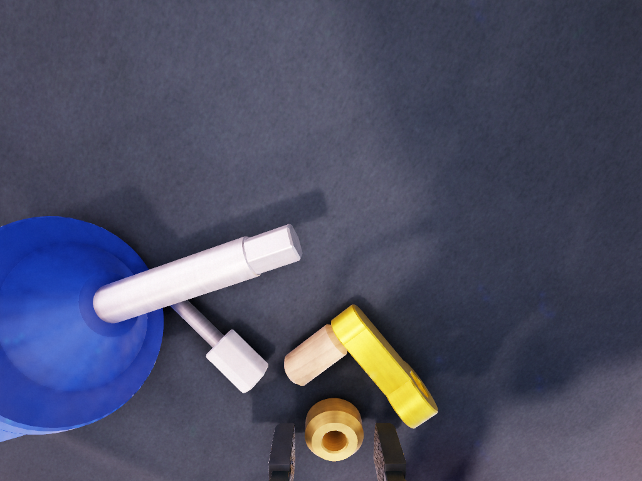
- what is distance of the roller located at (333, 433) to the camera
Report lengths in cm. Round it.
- approx. 13 cm
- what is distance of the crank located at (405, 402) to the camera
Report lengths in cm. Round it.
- approx. 10 cm
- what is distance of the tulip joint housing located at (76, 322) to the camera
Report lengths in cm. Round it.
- approx. 7 cm
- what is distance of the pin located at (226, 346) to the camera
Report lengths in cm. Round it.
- approx. 11 cm
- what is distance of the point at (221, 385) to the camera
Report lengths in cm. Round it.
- approx. 13 cm
